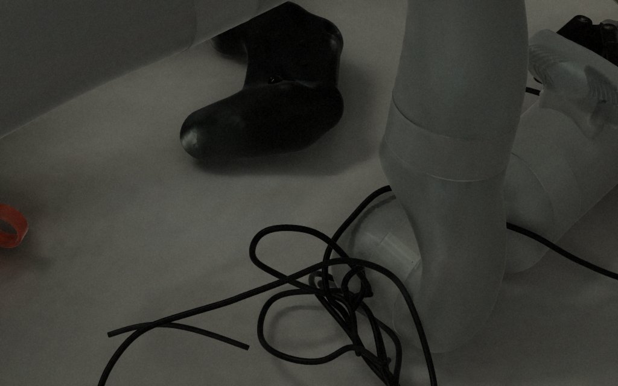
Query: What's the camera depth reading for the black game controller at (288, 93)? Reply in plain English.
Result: The depth of the black game controller at (288, 93) is 91.2cm.
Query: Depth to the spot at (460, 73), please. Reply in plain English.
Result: From the viewpoint of this photo, the spot at (460, 73) is 70.1cm away.
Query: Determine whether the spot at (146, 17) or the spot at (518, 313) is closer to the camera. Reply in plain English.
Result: The nearer to the camera, of the spot at (146, 17) and the spot at (518, 313), is the spot at (146, 17).
